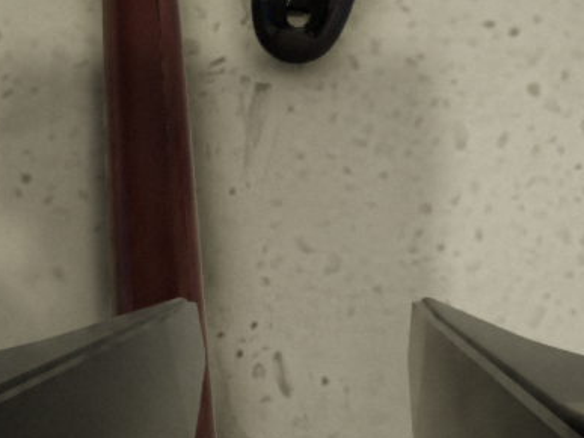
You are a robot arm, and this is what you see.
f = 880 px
In this image, the depth of the spot at <183, 284> is roughly 7.6 inches.
Relative to the camera, the spot at <461, 342> sits at a depth of 2.8 inches.
As the crow flies, the spot at <453, 135> to the spot at <465, 230> is 0.9 inches.
Measured from the camera, the spot at <465, 230> is 7.5 inches away.
